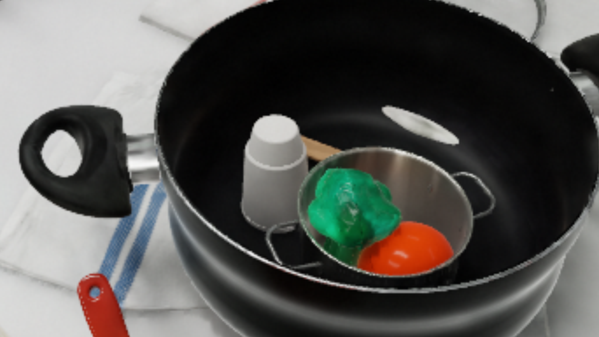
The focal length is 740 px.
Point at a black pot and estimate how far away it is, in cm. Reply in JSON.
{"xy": [543, 179], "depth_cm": 46.6}
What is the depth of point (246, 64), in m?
0.51
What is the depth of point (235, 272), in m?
0.36
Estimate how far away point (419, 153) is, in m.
0.53
